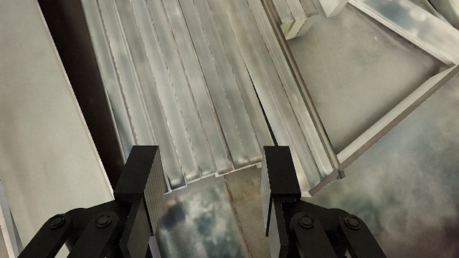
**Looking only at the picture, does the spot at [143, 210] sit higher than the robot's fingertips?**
No.

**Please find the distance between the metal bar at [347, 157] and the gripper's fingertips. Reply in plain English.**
Around 134 millimetres to the metal bar at [347, 157].

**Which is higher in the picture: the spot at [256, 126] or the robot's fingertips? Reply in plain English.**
In the picture, the spot at [256, 126] appears higher than the robot's fingertips.

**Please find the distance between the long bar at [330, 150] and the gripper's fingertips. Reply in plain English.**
Around 126 millimetres to the long bar at [330, 150].

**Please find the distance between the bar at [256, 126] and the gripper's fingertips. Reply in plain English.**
Around 104 millimetres to the bar at [256, 126].

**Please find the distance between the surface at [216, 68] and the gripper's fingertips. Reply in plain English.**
Around 119 millimetres to the surface at [216, 68].

